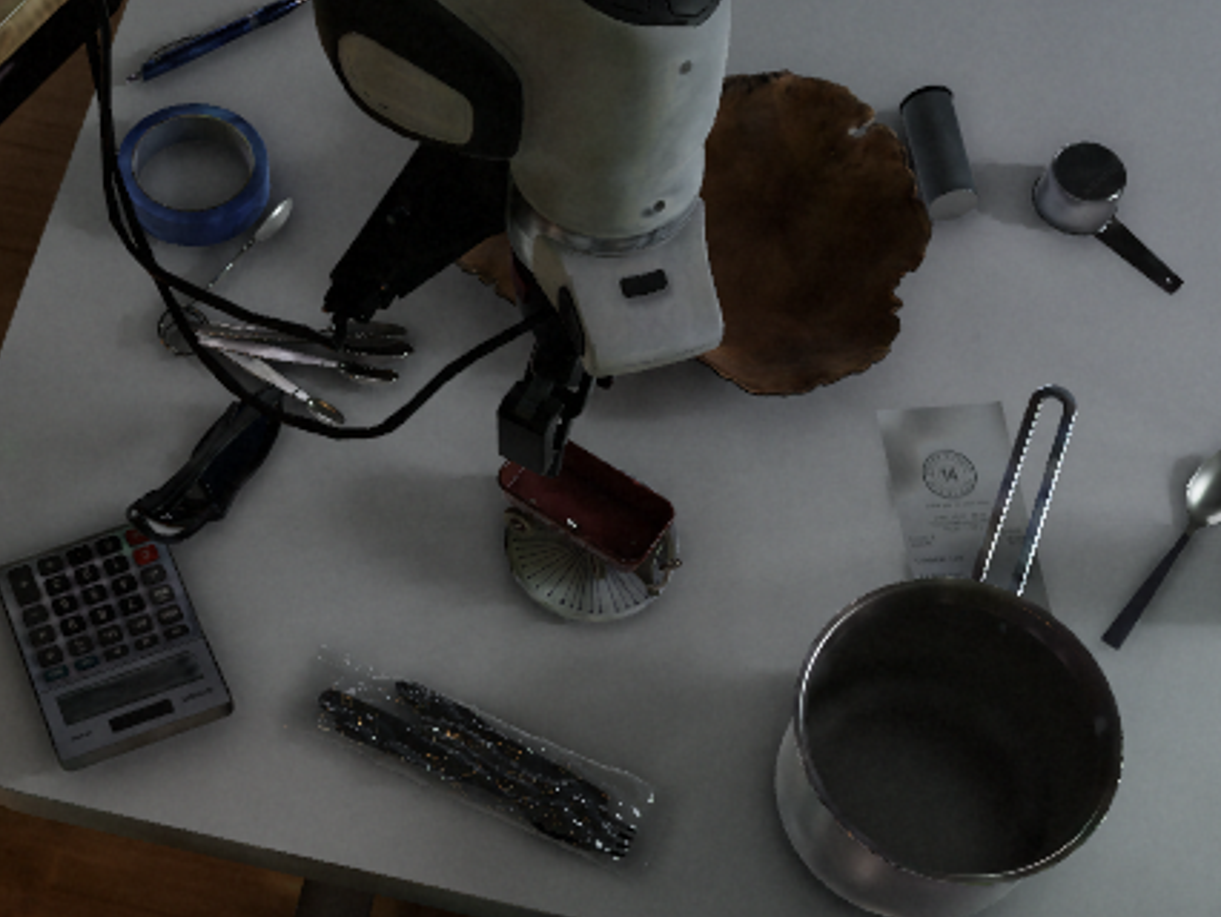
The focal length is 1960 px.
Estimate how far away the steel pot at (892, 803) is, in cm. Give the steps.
Actual size ≈ 15.9 cm
Opposite edges: (887, 584), (1117, 790)
Size in the image = √((1117 - 887)² + (790 - 584)²) = 309 px
Distance = focal length · actual size / size in the image = 1960 · 15.9 / 309 = 100.9 cm
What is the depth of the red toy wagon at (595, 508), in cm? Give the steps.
Actual size ≈ 5.2 cm
Opposite edges: (574, 544), (618, 470)
Size in the image = √((618 - 574)² + (544 - 470)²) = 86 px
Distance = focal length · actual size / size in the image = 1960 · 5.2 / 86 = 118.5 cm
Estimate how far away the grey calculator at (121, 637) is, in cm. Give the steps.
Actual size ≈ 10.1 cm
Opposite edges: (26, 672), (194, 612)
Size in the image = √((194 - 26)² + (672 - 612)²) = 178 px
Distance = focal length · actual size / size in the image = 1960 · 10.1 / 178 = 111.2 cm
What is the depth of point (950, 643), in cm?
110.1
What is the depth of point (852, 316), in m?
1.196
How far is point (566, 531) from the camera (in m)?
1.123
